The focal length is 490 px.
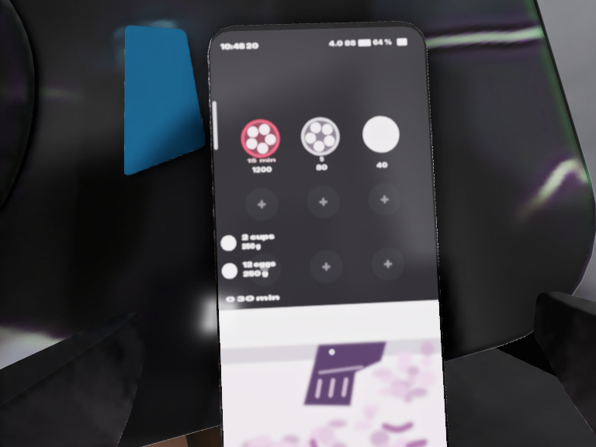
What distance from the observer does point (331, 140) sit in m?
0.16

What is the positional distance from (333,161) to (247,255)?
1.61 inches

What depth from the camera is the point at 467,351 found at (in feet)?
0.54

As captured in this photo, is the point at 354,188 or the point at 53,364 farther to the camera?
the point at 354,188

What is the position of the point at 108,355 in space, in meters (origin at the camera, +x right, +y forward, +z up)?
(-0.034, 0.087, -0.024)

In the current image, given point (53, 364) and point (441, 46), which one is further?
point (441, 46)

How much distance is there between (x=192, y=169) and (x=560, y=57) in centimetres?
67.6

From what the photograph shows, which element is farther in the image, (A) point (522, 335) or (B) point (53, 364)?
(A) point (522, 335)

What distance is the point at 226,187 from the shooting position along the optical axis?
0.15 meters

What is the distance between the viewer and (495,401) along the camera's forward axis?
43.7 centimetres

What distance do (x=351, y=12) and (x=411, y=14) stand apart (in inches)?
0.82

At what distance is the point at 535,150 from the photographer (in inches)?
6.64

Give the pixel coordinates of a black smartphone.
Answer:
[299, 207]

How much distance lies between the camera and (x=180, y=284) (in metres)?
0.16

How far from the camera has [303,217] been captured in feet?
0.51

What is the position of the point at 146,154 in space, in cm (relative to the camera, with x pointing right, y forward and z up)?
(-5.1, 16.2, 2.3)

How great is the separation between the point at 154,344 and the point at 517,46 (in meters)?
0.16

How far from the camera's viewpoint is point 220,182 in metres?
0.15
